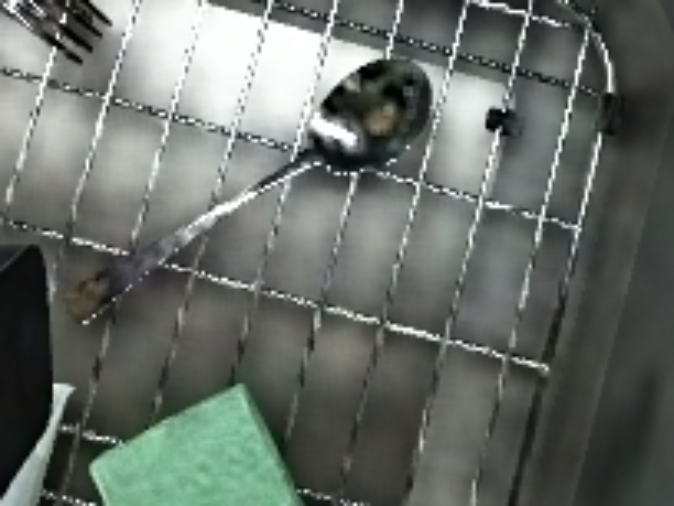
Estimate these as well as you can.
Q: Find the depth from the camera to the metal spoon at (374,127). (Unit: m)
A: 0.448 m.
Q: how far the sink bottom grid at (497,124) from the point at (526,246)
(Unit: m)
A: 0.057 m.
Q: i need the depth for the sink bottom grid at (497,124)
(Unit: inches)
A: 17.7 in.
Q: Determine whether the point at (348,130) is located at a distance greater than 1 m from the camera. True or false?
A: False.
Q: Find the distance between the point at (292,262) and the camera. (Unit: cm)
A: 47.5 cm.
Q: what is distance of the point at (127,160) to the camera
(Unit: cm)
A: 47.6 cm.
